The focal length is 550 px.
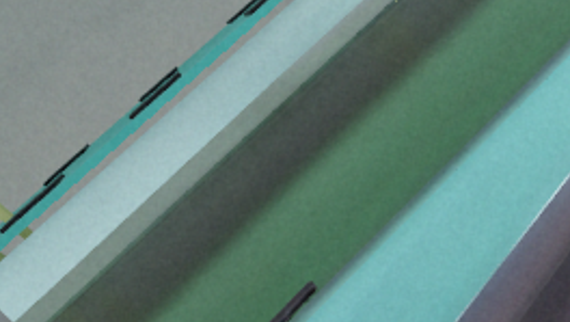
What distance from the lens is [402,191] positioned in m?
0.279

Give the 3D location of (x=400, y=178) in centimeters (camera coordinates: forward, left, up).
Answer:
(29.1, -6.3, -0.8)

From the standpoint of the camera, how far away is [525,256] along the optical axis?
16.1cm

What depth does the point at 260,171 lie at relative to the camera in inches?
19.19

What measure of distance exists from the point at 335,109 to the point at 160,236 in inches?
8.75

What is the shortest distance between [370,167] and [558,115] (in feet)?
0.416

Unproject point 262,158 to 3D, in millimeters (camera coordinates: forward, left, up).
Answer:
(514, 18, 4)

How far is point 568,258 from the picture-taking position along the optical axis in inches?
5.88

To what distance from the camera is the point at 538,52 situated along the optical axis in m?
0.282

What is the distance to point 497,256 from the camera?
188 mm

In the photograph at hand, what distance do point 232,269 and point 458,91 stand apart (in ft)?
0.598

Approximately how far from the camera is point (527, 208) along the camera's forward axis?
0.194m

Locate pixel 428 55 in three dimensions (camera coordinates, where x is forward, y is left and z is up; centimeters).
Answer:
(40.4, -11.1, 8.2)

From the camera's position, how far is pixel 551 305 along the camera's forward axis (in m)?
0.148

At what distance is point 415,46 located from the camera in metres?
0.442
